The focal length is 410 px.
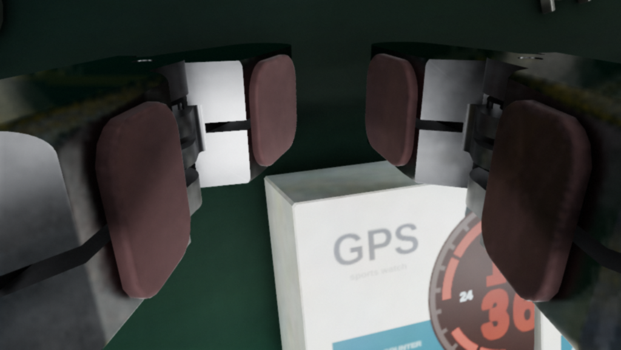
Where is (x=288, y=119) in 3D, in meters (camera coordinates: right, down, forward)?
(-0.007, -0.018, 0.131)

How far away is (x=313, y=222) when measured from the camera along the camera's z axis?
0.466 feet

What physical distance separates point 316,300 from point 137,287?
9.3 cm

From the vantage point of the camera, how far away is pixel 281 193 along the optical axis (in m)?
0.160

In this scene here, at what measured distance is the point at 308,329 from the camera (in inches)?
5.81

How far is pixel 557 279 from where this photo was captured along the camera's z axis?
0.059 metres

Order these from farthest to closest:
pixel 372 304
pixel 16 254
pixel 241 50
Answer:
pixel 372 304
pixel 241 50
pixel 16 254

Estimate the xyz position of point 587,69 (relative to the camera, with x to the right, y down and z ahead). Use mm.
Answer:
(50, -19, 74)

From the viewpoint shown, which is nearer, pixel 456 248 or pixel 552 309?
pixel 552 309

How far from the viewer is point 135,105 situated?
0.064 m

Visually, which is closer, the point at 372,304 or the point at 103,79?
the point at 103,79

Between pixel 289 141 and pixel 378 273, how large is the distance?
5.9cm

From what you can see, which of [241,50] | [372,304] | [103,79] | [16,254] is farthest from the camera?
[372,304]

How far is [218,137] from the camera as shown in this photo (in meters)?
0.108

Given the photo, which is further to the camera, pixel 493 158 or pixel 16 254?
pixel 493 158

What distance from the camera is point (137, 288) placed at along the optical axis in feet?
0.203

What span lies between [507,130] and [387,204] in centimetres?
8.2

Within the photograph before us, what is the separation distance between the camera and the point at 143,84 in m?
0.068

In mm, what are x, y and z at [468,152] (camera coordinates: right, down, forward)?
(40, -6, 105)

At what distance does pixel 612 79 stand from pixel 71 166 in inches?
3.12

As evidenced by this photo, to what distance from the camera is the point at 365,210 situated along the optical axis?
0.147 meters

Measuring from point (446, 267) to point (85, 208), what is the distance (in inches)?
5.40

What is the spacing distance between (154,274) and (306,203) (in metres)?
0.078
